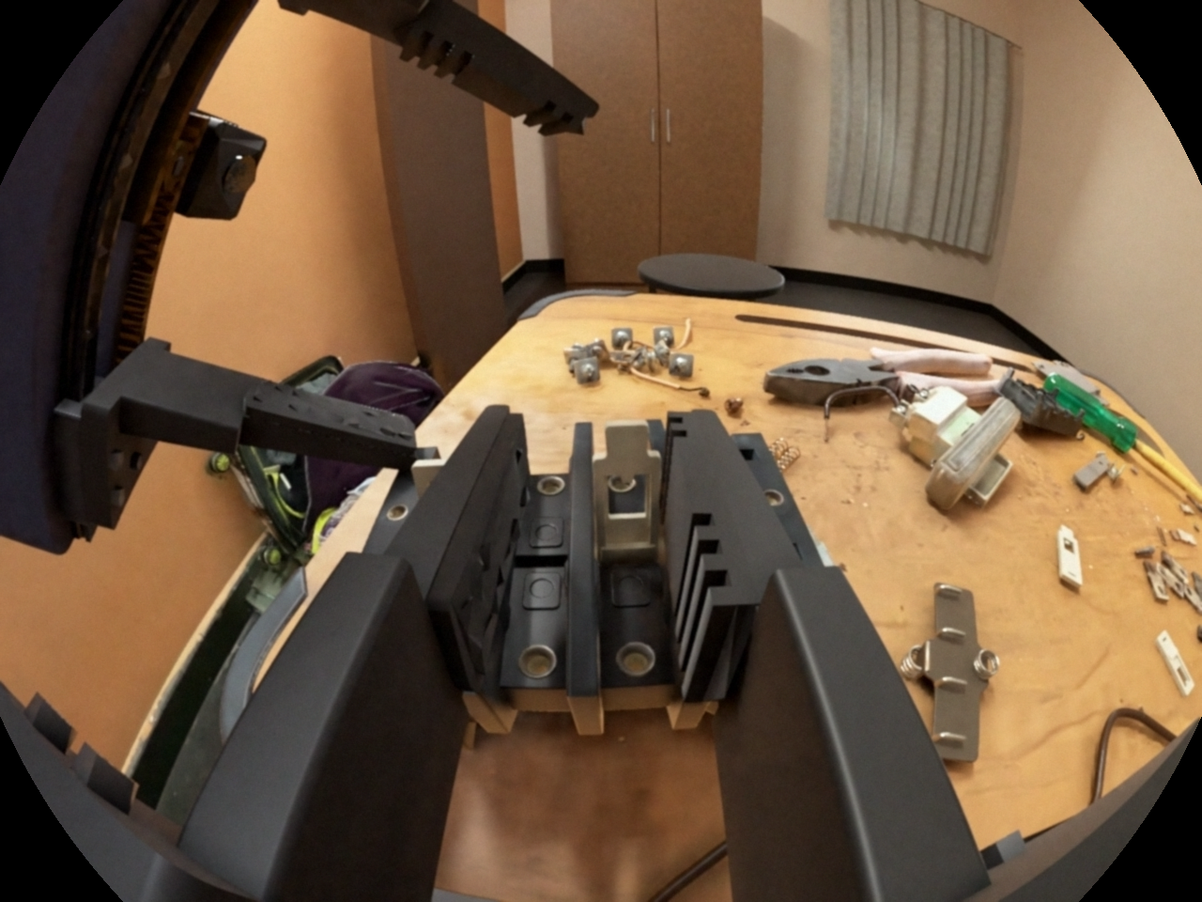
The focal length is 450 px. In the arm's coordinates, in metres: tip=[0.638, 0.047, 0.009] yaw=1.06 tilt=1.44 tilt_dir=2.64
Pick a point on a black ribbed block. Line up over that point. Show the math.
Black ribbed block: at (1022, 395)
Going straight down, the gripper lands at: (605, 574)
Gap right in the picture: about 0.242 m
Gap up in the picture: about 0.118 m
Picture right, in the arm's axes = (cos(yaw), sin(yaw)) = (cos(1.06), sin(1.06)) = (0.489, 0.872)
Picture up, in the arm's axes = (-sin(yaw), cos(yaw)) = (-0.872, 0.489)
Move = gap right * picture right + gap up * picture up = 0.242 * (0.489, 0.872) + 0.118 * (-0.872, 0.489) = (0.015, 0.269) m
Target = tip + move = (0.638, 0.047) + (0.015, 0.269) = (0.653, 0.316) m
Length of the move = sqrt(0.015^2 + 0.269^2) = 0.269 m
Lined up to begin with (within 0.02 m)? 0.269 >= 0.02, so no
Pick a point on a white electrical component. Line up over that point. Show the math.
White electrical component: at (963, 455)
Going straight down, the gripper lands at: (605, 574)
Gap right in the picture: about 0.141 m
Gap up in the picture: about 0.061 m
Picture right, in the arm's axes = (cos(yaw), sin(yaw)) = (cos(1.06), sin(1.06)) = (0.489, 0.872)
Picture up, in the arm's axes = (-sin(yaw), cos(yaw)) = (-0.872, 0.489)
Move = gap right * picture right + gap up * picture up = 0.141 * (0.489, 0.872) + 0.061 * (-0.872, 0.489) = (0.016, 0.153) m
Target = tip + move = (0.638, 0.047) + (0.016, 0.153) = (0.654, 0.200) m
Length of the move = sqrt(0.016^2 + 0.153^2) = 0.154 m
Lined up to begin with (within 0.02 m)? 0.154 >= 0.02, so no
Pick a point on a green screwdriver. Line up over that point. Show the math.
Green screwdriver: at (1098, 418)
Going straight down, the gripper lands at: (605, 574)
Gap right in the picture: about 0.345 m
Gap up in the picture: about 0.111 m
Picture right, in the arm's axes = (cos(yaw), sin(yaw)) = (cos(1.06), sin(1.06)) = (0.489, 0.872)
Picture up, in the arm's axes = (-sin(yaw), cos(yaw)) = (-0.872, 0.489)
Move = gap right * picture right + gap up * picture up = 0.345 * (0.489, 0.872) + 0.111 * (-0.872, 0.489) = (0.072, 0.355) m
Target = tip + move = (0.638, 0.047) + (0.072, 0.355) = (0.710, 0.402) m
Length of the move = sqrt(0.072^2 + 0.355^2) = 0.362 m
Lined up to begin with (within 0.02 m)? 0.362 >= 0.02, so no
